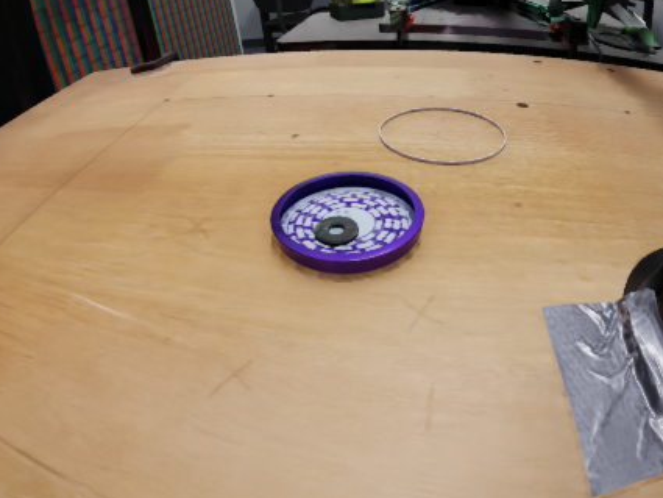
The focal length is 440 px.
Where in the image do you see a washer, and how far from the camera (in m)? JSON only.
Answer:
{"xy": [348, 234], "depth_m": 0.180}

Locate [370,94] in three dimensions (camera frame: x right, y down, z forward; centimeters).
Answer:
(3.2, -11.7, 31.9)

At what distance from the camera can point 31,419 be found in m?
0.117

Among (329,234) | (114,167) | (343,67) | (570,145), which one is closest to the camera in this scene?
(329,234)

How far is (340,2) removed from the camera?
62.8 cm

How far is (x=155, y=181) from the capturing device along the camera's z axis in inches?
9.36

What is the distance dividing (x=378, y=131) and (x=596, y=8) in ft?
1.786

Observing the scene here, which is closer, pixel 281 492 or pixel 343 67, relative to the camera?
pixel 281 492

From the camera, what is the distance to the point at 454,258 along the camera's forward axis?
171mm

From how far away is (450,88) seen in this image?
0.320m

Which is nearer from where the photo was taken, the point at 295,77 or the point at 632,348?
the point at 632,348

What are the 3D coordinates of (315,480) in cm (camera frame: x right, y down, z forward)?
(-0.3, 6.2, 10.7)

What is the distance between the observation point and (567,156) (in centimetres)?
22.7

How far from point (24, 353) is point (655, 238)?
277mm

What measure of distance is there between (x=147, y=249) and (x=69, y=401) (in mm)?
84

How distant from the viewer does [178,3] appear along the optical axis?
1.062 meters

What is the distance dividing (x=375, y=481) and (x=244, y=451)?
3.7cm

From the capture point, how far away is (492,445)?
0.360ft
